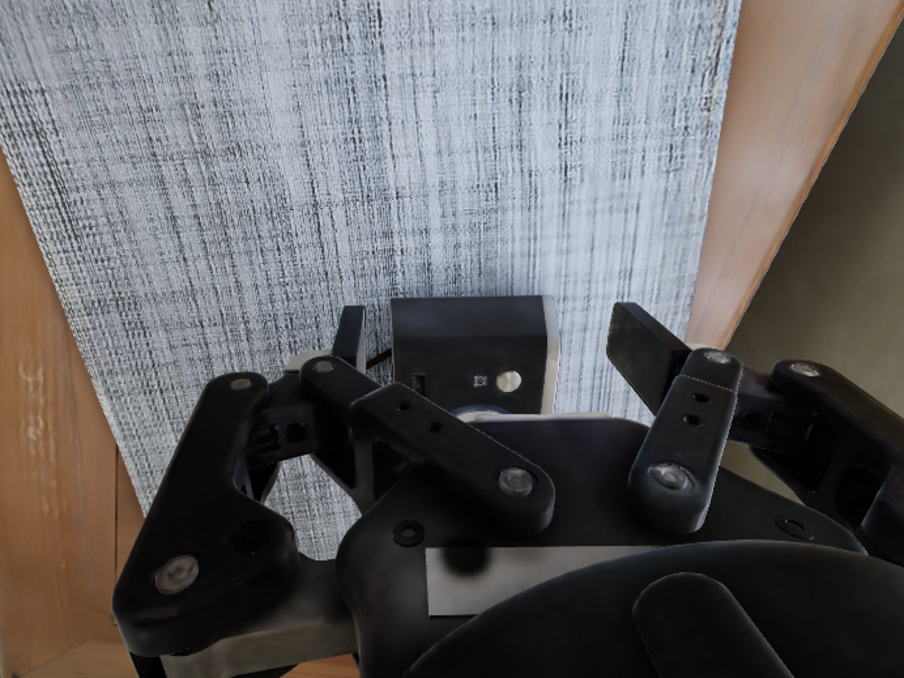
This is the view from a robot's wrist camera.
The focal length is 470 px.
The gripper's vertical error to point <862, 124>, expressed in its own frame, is 2.3 inches up.
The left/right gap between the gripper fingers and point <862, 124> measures 10.7 inches right.
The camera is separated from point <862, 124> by 12.0 inches.
